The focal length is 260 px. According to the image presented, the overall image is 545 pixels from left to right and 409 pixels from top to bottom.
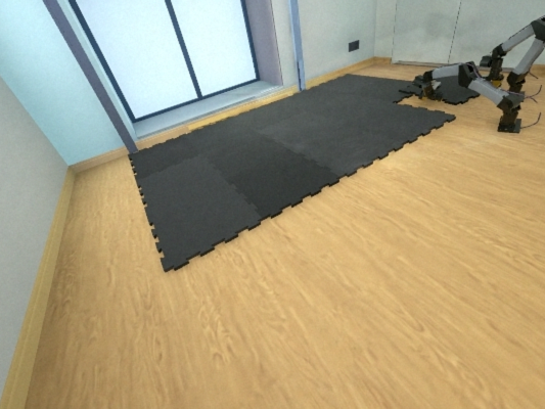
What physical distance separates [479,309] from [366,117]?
4.815 ft

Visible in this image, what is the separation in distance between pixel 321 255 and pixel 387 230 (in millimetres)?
285

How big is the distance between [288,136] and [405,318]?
4.594 ft

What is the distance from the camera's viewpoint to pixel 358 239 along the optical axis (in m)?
1.03

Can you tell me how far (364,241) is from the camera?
1018 millimetres

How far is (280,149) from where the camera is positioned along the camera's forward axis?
1727 millimetres

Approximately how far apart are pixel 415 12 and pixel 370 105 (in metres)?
1.25

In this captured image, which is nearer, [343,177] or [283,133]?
[343,177]

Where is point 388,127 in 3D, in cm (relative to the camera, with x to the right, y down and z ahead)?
(75.6, -50.3, 169.8)

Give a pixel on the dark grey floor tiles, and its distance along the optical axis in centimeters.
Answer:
[232, 201], 135.9 centimeters

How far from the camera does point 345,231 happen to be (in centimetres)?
107.8

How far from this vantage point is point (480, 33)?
2.11 m

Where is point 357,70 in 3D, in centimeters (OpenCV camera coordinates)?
(97.7, -153.6, 297.4)

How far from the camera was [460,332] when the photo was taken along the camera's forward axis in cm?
71.5

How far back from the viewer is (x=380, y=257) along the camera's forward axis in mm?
950

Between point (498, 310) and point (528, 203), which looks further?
point (528, 203)

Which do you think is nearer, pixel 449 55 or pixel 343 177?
pixel 343 177

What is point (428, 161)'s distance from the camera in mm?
1358
